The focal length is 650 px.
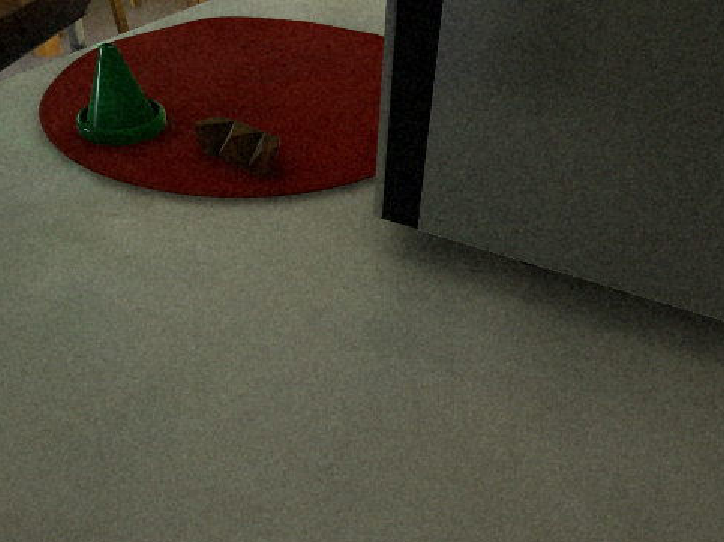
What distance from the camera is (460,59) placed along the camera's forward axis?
325 mm

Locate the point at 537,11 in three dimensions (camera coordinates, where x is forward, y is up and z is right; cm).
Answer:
(29.5, 12.2, 8.2)

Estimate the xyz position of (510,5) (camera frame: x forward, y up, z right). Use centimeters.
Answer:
(29.9, 12.6, 7.0)

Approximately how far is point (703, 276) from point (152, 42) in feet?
1.93

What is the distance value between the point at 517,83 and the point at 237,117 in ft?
1.02

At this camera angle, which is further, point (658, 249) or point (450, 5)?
point (658, 249)

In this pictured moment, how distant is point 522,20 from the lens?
301 millimetres

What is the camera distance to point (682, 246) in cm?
33.4

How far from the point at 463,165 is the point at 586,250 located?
0.273 ft

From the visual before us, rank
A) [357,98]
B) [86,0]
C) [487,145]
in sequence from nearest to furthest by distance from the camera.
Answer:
[487,145], [357,98], [86,0]

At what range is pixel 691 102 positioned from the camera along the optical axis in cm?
29.0

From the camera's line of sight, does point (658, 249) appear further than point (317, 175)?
No

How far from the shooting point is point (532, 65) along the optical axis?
0.31 m

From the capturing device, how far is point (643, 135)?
0.31 m

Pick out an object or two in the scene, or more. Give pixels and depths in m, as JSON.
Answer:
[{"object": "green cone", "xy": [111, 125], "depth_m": 0.518}]

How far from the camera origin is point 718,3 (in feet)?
0.86

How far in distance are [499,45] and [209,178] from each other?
0.26 meters

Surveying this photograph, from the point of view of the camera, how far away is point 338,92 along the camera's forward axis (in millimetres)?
613
